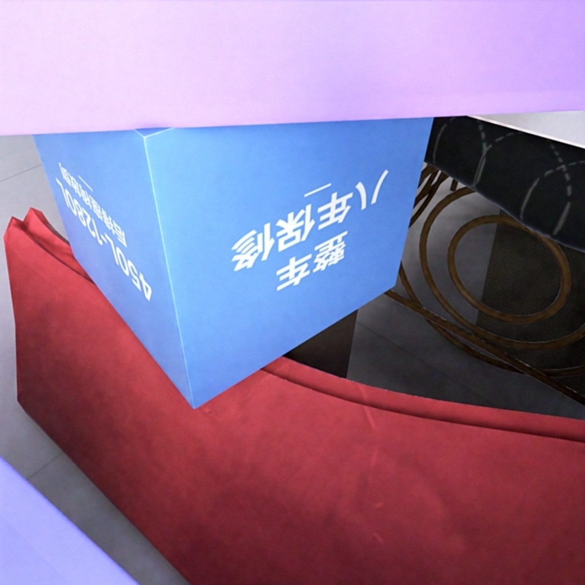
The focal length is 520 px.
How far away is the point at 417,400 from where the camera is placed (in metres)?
0.537

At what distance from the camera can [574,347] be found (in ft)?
3.358

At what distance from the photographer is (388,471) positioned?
527mm

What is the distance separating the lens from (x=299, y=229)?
465 mm

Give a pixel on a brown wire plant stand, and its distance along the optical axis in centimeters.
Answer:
(415,301), 101.9 centimeters

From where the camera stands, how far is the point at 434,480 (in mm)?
507

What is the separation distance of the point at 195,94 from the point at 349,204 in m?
0.216

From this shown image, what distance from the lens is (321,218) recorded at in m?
0.478

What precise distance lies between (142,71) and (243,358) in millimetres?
301

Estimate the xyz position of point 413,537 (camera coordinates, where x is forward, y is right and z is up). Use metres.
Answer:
(0.515, 0.120, -0.243)

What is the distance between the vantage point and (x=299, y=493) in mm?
567

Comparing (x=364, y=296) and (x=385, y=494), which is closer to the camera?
(x=385, y=494)

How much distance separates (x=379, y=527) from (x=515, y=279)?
2.625 ft

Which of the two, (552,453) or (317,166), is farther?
(552,453)

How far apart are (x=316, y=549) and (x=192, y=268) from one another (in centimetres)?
35.0

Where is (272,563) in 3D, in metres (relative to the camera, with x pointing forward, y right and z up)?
(0.589, -0.023, -0.308)

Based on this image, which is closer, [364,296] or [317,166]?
[317,166]

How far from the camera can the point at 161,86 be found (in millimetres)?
306
